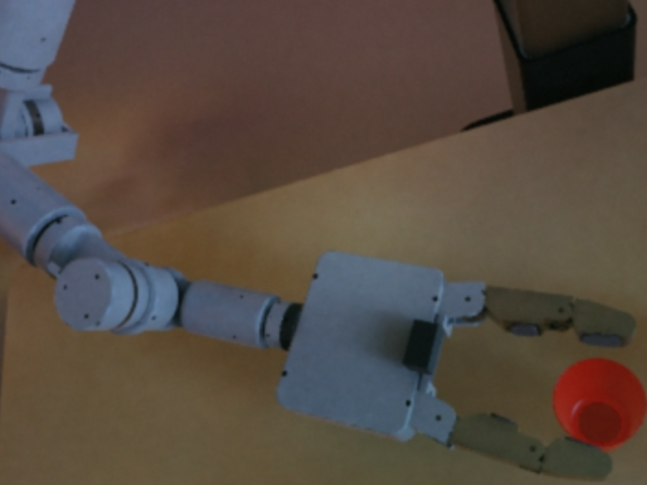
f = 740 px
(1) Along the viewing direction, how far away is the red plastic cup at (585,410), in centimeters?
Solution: about 71 centimetres
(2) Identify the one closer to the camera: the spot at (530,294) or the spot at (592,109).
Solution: the spot at (530,294)
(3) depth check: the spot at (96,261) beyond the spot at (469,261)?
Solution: no
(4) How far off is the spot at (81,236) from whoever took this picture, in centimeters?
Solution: about 74 centimetres
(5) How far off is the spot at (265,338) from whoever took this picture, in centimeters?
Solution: about 70 centimetres
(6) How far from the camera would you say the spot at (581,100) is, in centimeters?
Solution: about 87 centimetres
